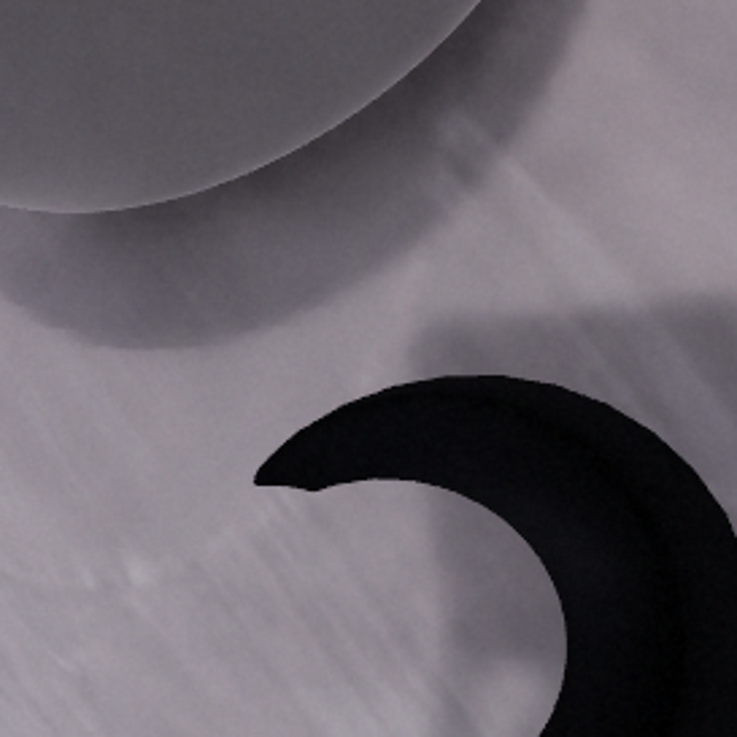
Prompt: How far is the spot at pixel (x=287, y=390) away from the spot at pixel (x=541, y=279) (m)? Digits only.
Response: 0.043

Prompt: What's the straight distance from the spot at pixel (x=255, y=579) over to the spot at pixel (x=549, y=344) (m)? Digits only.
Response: 0.062

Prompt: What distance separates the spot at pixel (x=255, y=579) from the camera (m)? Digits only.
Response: 0.113

